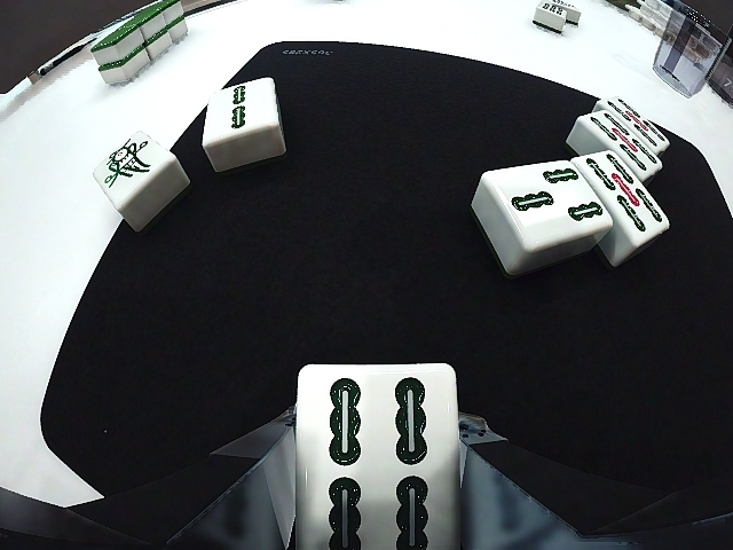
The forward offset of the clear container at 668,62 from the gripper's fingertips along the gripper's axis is 12 cm.
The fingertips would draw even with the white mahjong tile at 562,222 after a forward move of 2 cm.
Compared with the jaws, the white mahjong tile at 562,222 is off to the right.
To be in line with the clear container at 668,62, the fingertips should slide 31 cm to the right.
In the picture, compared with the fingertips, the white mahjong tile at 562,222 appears higher.
